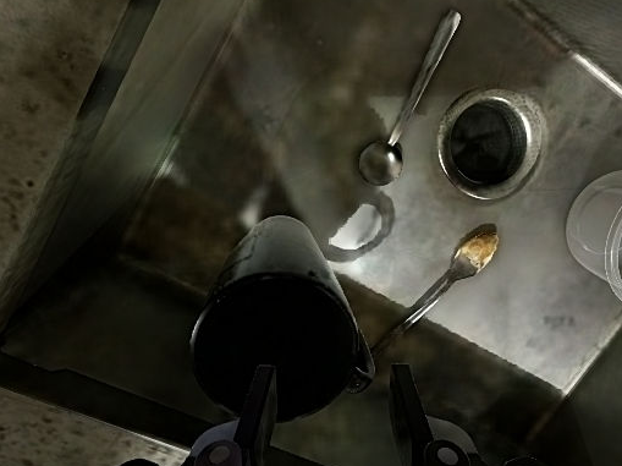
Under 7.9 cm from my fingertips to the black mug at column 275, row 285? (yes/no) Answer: no
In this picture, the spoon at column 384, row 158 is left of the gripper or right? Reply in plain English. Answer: From what I can see, right.
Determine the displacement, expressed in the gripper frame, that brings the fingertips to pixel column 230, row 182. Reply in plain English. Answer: It needs 9.4 cm left, 6.2 cm up and 19.3 cm forward.
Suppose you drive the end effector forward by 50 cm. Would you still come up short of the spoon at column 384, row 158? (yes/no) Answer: no
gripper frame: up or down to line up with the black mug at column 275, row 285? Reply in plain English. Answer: In gripper coordinates, the vertical direction toward the black mug at column 275, row 285 is down.
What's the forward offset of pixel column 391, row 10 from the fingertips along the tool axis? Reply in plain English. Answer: About 20.2 cm, forward only.
